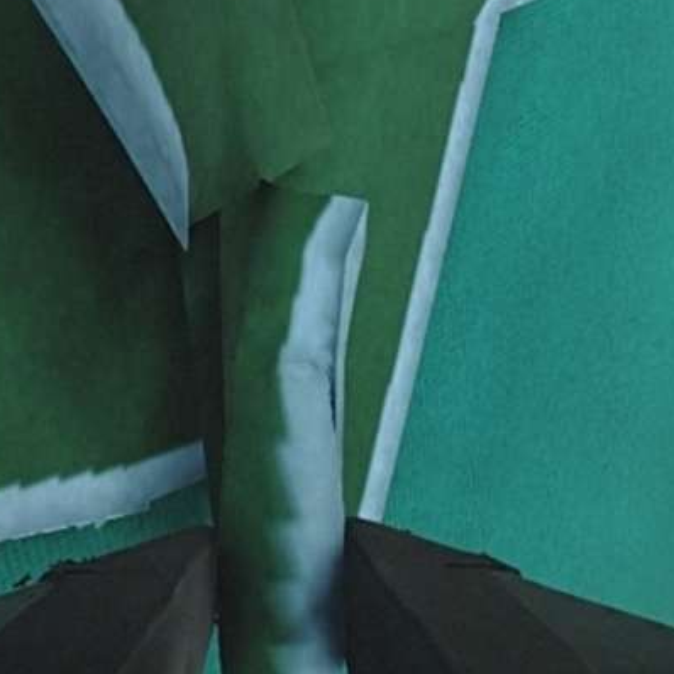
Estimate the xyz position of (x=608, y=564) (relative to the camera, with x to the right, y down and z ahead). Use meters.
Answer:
(0.062, 0.052, 0.317)

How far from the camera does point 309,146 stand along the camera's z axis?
172 millimetres

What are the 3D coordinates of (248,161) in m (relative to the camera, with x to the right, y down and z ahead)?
(-0.010, -0.020, 0.156)

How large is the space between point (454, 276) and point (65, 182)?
0.095m

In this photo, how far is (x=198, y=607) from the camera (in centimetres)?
13.2

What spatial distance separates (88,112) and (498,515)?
140 mm

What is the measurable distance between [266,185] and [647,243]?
0.158 meters

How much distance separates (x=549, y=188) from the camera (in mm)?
260

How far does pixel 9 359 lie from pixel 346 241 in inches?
2.00

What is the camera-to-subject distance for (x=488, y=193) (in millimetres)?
245

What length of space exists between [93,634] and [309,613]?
0.044 metres

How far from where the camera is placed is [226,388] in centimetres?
17.9

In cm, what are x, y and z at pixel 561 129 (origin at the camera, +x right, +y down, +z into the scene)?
(4.3, -4.0, 25.8)

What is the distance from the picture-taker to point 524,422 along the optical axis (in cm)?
27.3

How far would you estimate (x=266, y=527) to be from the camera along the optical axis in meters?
0.135

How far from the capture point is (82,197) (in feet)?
0.554

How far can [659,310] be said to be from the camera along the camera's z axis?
12.07 inches
